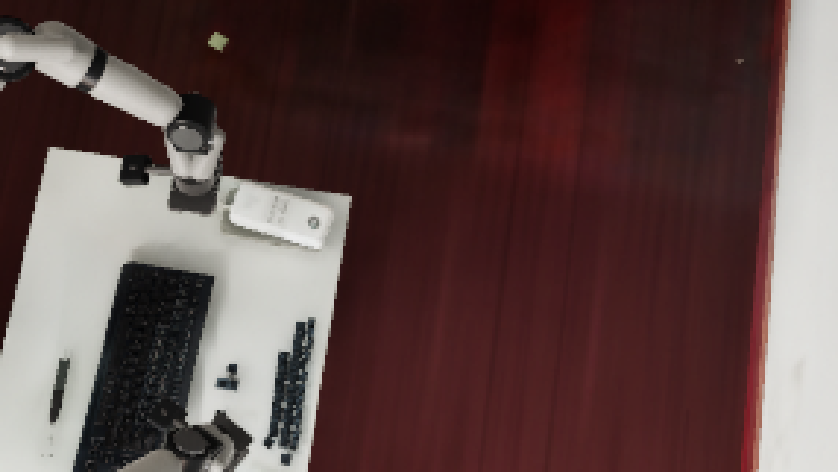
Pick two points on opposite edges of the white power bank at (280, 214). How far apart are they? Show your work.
Actual size ≈ 15.0 cm
Opposite edges: (234, 200), (327, 229)
Size in the image = √((327 - 234)² + (229 - 200)²) = 97 px
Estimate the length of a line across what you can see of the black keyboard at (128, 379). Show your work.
Actual size ≈ 14.1 cm
Opposite edges: (96, 372), (187, 394)
Size in the image = √((187 - 96)² + (394 - 372)²) = 94 px
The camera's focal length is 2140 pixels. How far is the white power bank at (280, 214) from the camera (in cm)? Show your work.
Distance from the camera = focal length × actual size / size in the image = 2140 × 15.0 / 97 = 330.9 cm
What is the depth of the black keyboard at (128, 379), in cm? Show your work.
Distance from the camera = focal length × actual size / size in the image = 2140 × 14.1 / 94 = 321.0 cm
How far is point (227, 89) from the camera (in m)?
4.188
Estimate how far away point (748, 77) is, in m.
4.205
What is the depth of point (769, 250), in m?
3.957
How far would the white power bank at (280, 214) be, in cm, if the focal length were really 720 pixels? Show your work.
Distance from the camera = focal length × actual size / size in the image = 720 × 15.0 / 97 = 111.3 cm
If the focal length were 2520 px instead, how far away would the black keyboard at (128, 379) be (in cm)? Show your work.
Distance from the camera = focal length × actual size / size in the image = 2520 × 14.1 / 94 = 378.0 cm
